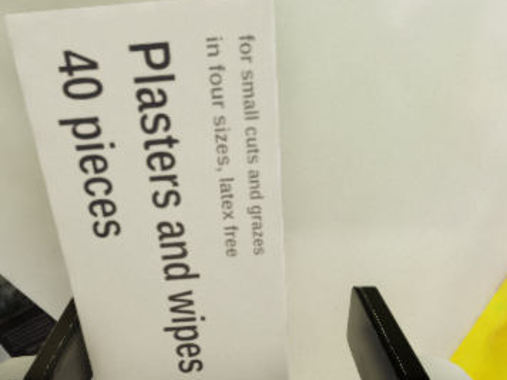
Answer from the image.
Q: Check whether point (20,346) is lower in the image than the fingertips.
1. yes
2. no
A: 1
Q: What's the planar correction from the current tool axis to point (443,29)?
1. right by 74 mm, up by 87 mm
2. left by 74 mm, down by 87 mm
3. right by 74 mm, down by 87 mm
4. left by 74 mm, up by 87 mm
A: 1
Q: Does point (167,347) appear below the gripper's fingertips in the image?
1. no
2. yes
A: 2
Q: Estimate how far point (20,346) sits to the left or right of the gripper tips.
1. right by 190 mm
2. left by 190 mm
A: 2
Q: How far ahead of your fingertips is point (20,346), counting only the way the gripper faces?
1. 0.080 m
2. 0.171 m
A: 2
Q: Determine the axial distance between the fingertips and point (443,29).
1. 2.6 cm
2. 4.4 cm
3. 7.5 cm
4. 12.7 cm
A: 1
